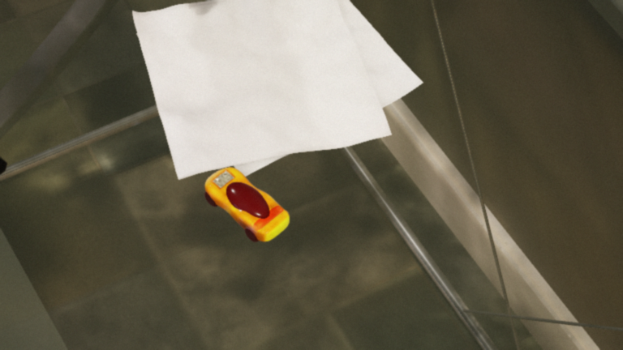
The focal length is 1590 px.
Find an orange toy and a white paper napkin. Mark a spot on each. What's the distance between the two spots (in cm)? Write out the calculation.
Orange toy: pixel (248, 201), depth: about 115.2 cm
White paper napkin: pixel (216, 50), depth: about 124.9 cm
Offset across the image: about 12.0 cm
Depth offset = 124.9 - 115.2 = 9.7 cm
Straight-line distance = sqrt(offset across the image^2 + depth offset^2) = sqrt(12.0^2 + 9.7^2) = 15.4 cm
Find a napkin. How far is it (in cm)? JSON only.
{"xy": [373, 57], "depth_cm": 125.6}
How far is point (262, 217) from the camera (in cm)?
114.9
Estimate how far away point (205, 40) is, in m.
1.256
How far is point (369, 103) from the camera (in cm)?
122.5
